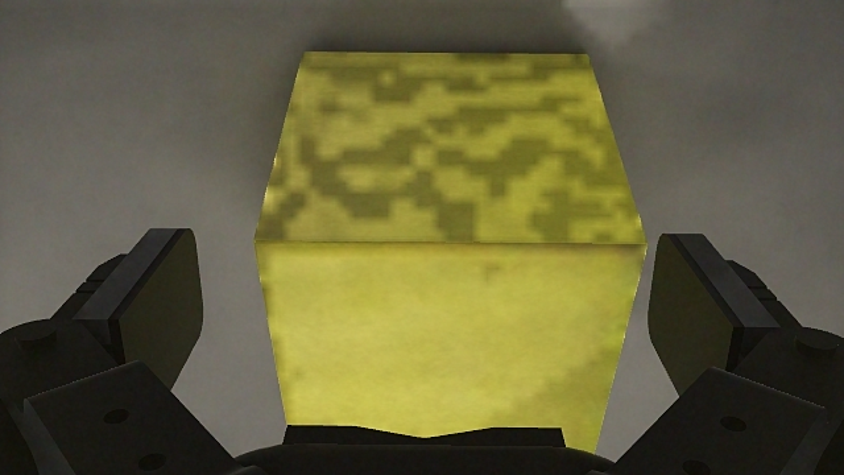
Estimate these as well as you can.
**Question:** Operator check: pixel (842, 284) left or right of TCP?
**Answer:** Right.

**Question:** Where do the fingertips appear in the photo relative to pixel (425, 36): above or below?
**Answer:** Below.

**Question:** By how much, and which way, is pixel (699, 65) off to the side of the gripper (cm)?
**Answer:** 5.5 cm right.

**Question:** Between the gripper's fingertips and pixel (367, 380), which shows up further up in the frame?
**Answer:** The gripper's fingertips.

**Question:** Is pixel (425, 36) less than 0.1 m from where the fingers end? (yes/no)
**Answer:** Yes.

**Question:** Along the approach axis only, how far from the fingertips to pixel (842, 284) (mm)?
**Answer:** Approximately 41 mm.

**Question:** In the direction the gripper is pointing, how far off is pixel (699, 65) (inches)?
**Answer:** Approximately 0.9 in.

